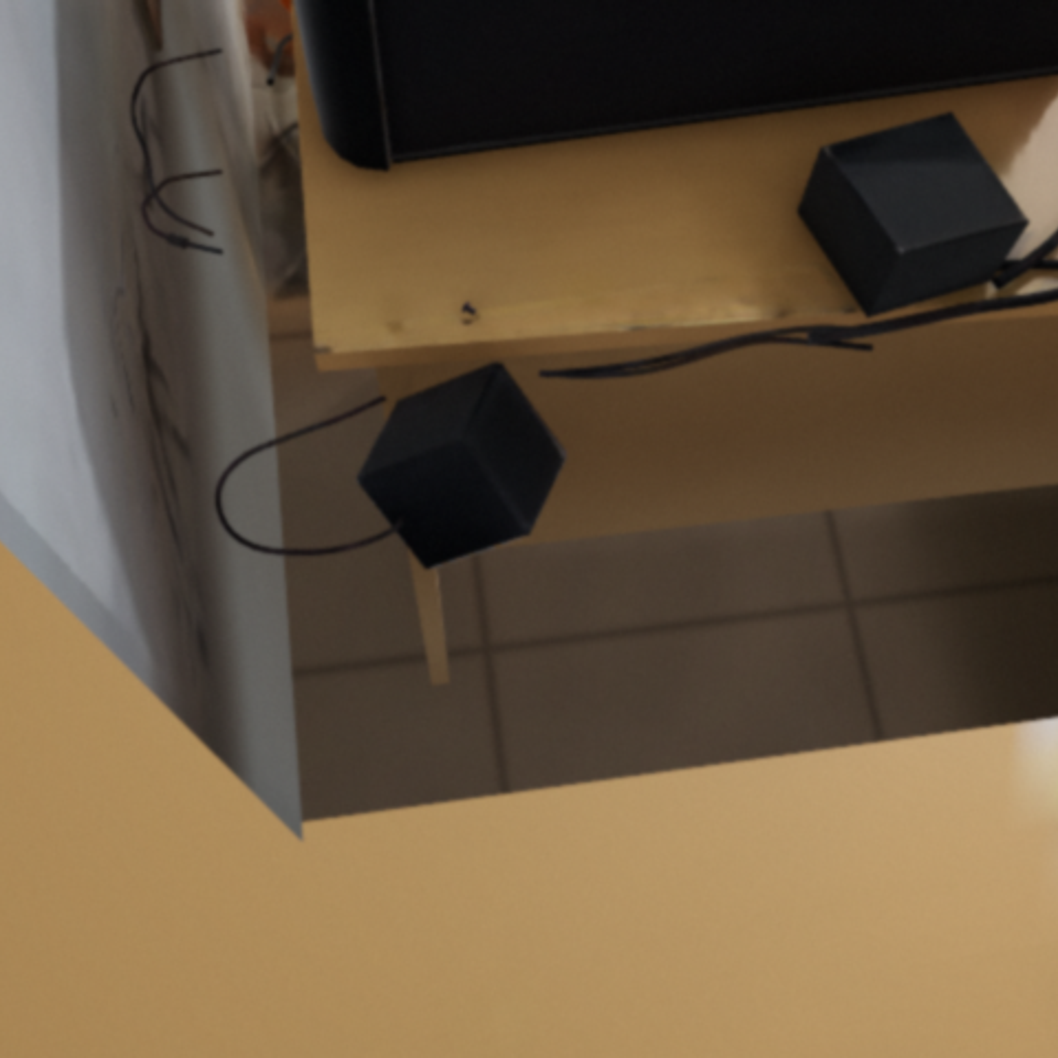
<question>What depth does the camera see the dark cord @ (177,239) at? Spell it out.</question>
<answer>Six hundred sixty-four millimetres</answer>
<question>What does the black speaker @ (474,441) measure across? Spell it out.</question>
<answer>Ninety-five millimetres</answer>
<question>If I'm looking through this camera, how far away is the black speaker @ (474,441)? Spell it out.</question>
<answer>Six hundred millimetres</answer>
